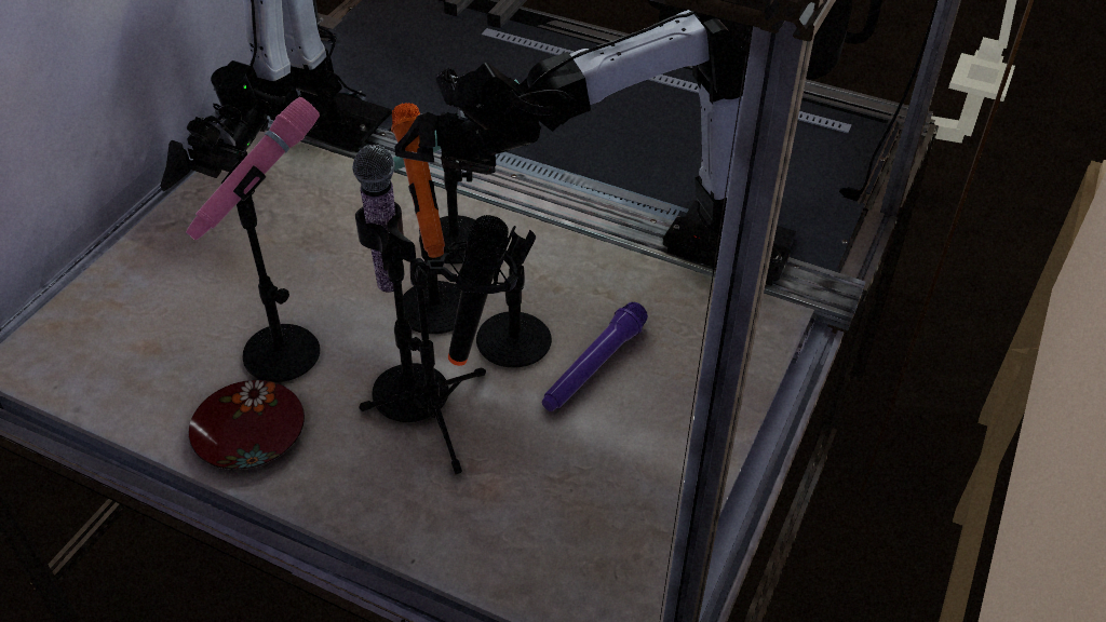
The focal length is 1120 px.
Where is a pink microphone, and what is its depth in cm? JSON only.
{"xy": [301, 120], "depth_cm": 148.1}
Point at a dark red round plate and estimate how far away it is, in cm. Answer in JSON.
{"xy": [237, 415], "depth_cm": 162.4}
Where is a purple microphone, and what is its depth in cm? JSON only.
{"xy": [635, 314], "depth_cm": 171.5}
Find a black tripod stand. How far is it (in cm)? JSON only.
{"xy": [464, 284], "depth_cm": 140.5}
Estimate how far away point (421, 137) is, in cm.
154.4
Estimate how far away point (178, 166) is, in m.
1.835
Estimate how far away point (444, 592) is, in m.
1.432
